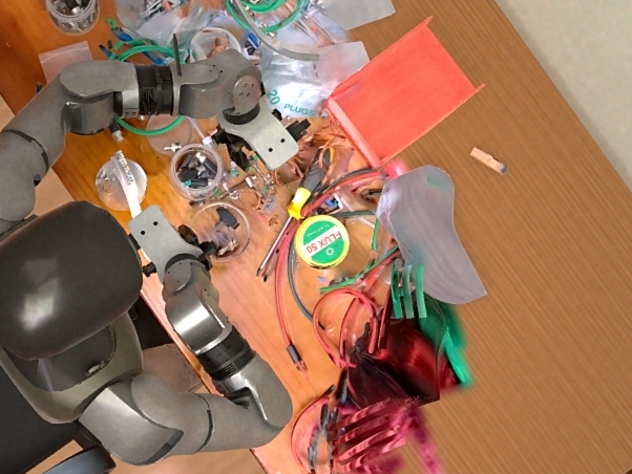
The camera is separated from the red bin near (416,97) by 1.37 m.
The distance from the point at (217,440) to the translucent grey bag near (416,192) is 0.47 m.
In camera coordinates, the translucent grey bag near (416,192) has a depth of 1.30 m.
The distance from the camera to the point at (217,440) is 1.01 m.
The depth of the point at (302,164) is 1.33 m.
